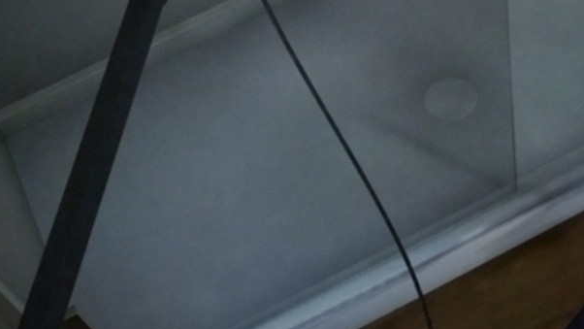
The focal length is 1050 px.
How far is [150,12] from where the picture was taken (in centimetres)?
79.2

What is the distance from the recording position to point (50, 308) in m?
0.660

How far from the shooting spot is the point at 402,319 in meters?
1.864

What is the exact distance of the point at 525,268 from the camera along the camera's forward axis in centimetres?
186.9

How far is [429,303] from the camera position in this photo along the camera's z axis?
6.138 ft

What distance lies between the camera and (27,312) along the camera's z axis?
661 mm

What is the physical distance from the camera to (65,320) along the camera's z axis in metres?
1.517

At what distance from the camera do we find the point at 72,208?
0.700m

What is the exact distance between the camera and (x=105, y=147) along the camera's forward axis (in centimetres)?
72.5
